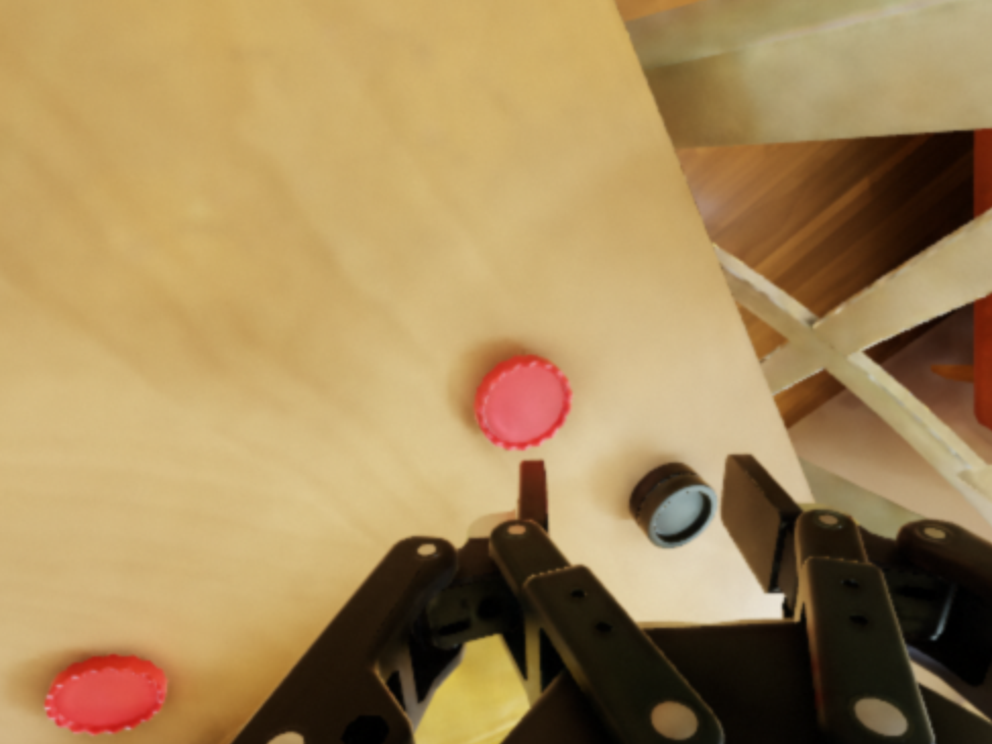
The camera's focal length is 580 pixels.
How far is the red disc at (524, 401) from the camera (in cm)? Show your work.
Actual size ≈ 3.1 cm
Edge pixels: (488, 438), (557, 368)
Size in pixels = sqrt((557 - 488)^2 + (438 - 368)^2) = 98 px
Distance = focal length * actual size / size in pixels = 580 * 3.1 / 98 = 18.3 cm
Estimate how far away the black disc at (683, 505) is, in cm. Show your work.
Actual size ≈ 3.1 cm
Edge pixels: (649, 540), (706, 483)
Size in pixels = sqrt((706 - 649)^2 + (540 - 483)^2) = 81 px
Distance = focal length * actual size / size in pixels = 580 * 3.1 / 81 = 22.2 cm
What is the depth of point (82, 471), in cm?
15.1
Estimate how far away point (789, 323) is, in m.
0.316
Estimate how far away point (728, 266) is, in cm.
31.5
